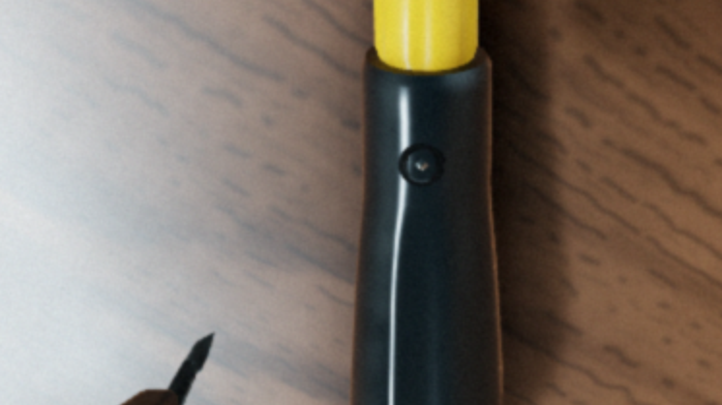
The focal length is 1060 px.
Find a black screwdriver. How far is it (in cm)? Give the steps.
Pixel: (451, 330)
Opposite edges: (362, 137), (491, 137)
Apparent size = 491 - 362 = 129 px
Real size ≈ 1.7 cm
Depth = focal length · real size / apparent size = 1060 · 1.7 / 129 = 14.0 cm
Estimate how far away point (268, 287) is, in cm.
16.6
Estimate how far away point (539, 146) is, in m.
0.152
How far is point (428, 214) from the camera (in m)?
0.137
